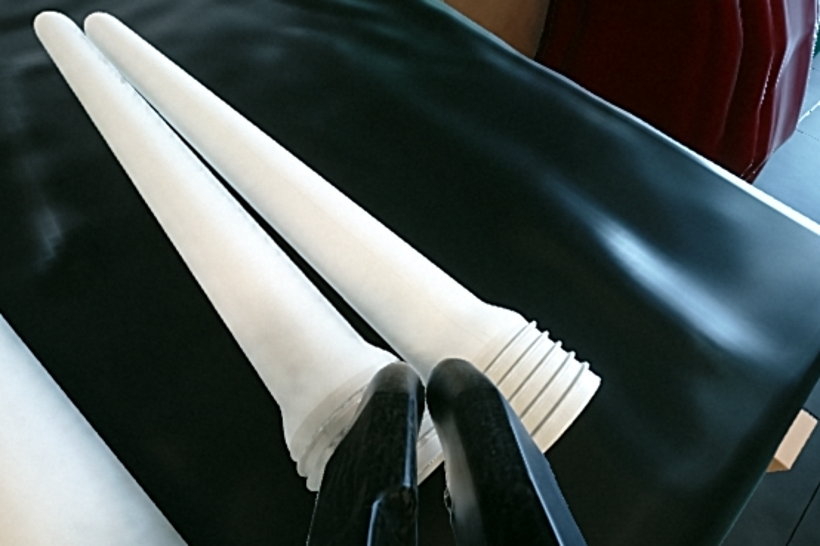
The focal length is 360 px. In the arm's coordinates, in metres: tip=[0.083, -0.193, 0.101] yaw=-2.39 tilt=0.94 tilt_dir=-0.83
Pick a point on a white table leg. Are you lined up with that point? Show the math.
White table leg: at (273, 295)
Where the gripper would land if it went straight down: (419, 392)
Error right in the image ≈ -0.054 m
Error up in the image ≈ 0.037 m
Image right, in the arm's axes = (cos(yaw), sin(yaw)) = (cos(-2.39), sin(-2.39)) = (-0.731, -0.683)
Image up, in the arm's axes = (-sin(yaw), cos(yaw)) = (0.683, -0.731)
Move = error right · image right + error up · image up = -0.054 · (-0.731, -0.683) + 0.037 · (0.683, -0.731) = (0.065, 0.010) m
Goal = tip + move = (0.083, -0.193) + (0.065, 0.010) = (0.148, -0.183) m
Length of the move = √(0.065² + 0.010²) = 0.066 m
Lined up (within 0.02 m)? 0.066 ≥ 0.02, so no
